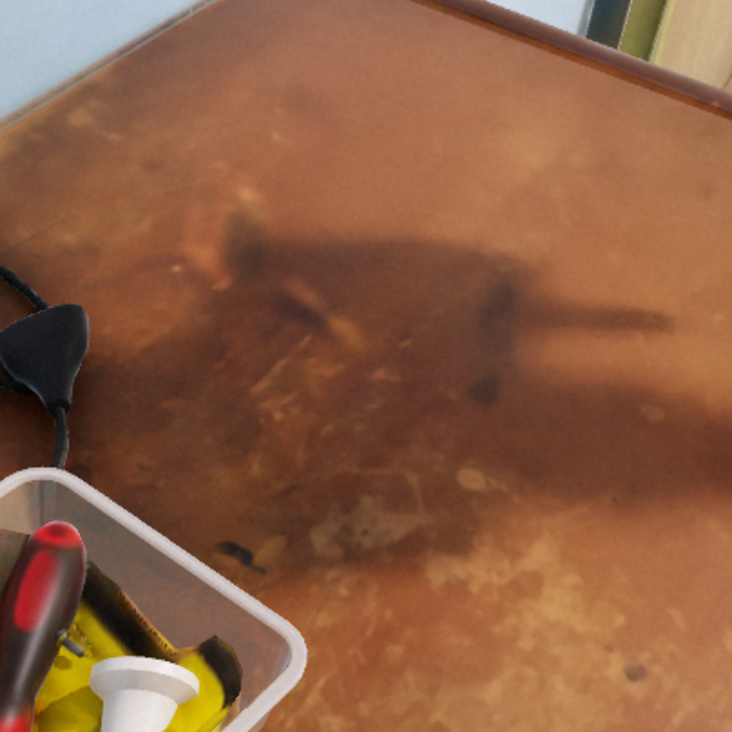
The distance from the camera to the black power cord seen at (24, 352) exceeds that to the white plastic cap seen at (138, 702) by 0.13 m.
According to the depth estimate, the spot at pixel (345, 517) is 0.51 m from the camera.
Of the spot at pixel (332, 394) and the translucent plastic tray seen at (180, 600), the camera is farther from the spot at pixel (332, 394).
